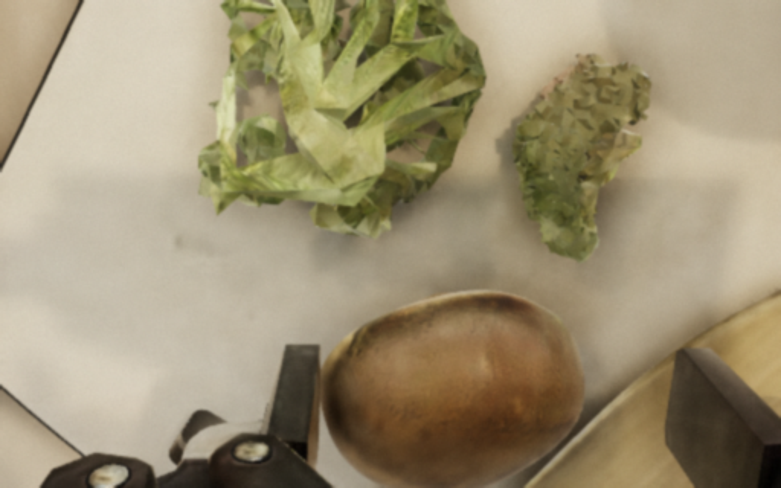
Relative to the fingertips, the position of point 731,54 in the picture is higher.
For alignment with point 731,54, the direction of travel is right.
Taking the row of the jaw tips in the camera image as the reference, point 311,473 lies below it.
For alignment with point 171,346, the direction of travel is left.
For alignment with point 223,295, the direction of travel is left.
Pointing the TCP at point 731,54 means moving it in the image up.
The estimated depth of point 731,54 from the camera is 16.8 cm.
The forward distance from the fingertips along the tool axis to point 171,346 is 3.1 cm.
